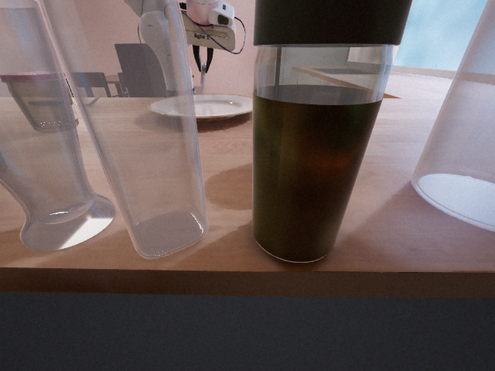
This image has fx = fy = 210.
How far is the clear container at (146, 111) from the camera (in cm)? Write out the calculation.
Real size ~ 5.3 cm
Edge pixels: (88, 132), (193, 96)
Size in the image = sqrt((193 - 88)**2 + (132 - 96)**2) = 111 px
Distance from the camera = focal length * real size / size in the image = 210 * 5.3 / 111 = 10.0 cm
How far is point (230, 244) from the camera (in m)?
0.164
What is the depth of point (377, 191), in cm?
22.8
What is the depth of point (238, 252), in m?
0.158
